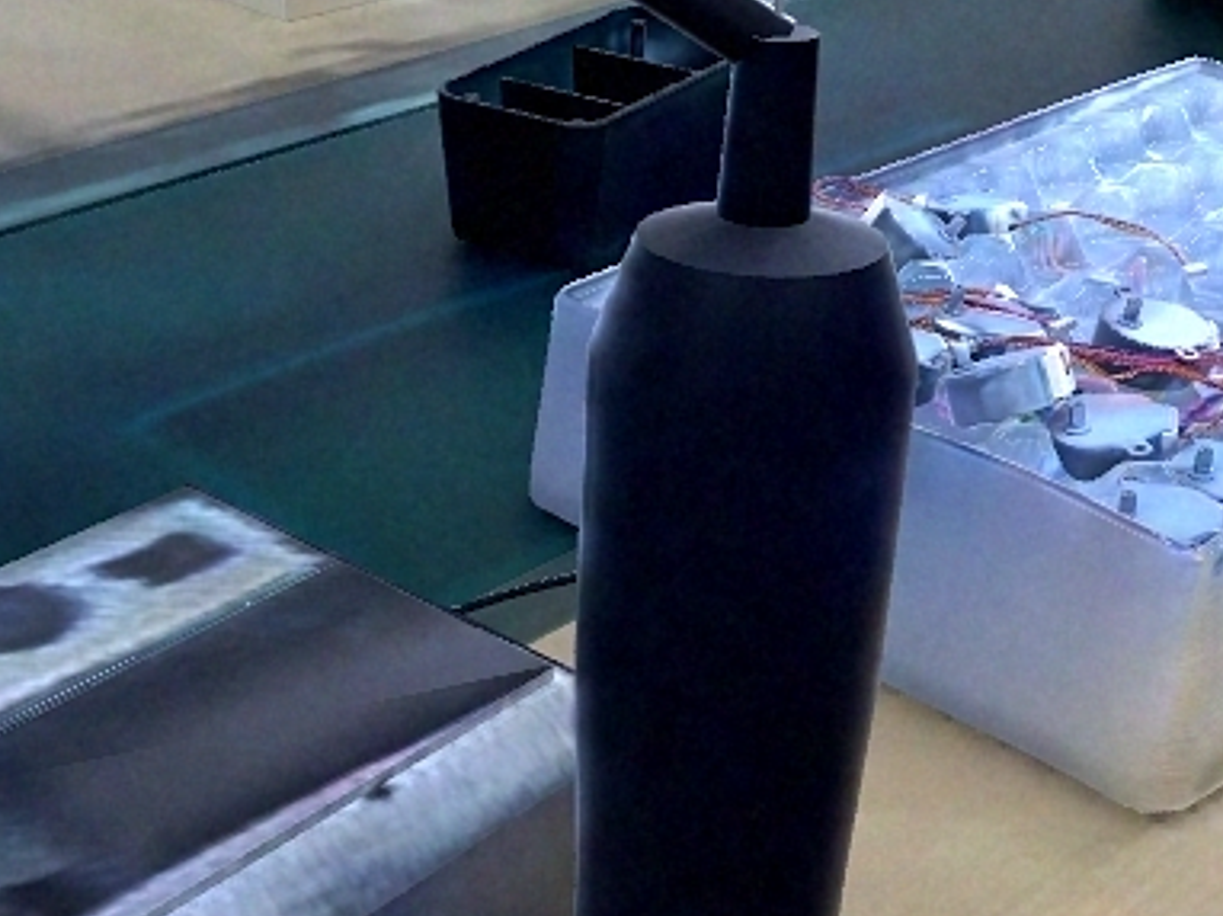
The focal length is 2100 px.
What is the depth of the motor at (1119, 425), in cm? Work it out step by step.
Physical size ≈ 4.1 cm
Endpoints: (1053, 443), (1176, 410)
Apparent size = √((1176 - 1053)² + (443 - 410)²) = 127 px
Distance = focal length · physical size / apparent size = 2100 · 4.1 / 127 = 67.8 cm
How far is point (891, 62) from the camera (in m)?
1.255
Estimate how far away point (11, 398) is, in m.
0.848
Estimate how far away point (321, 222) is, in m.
1.017
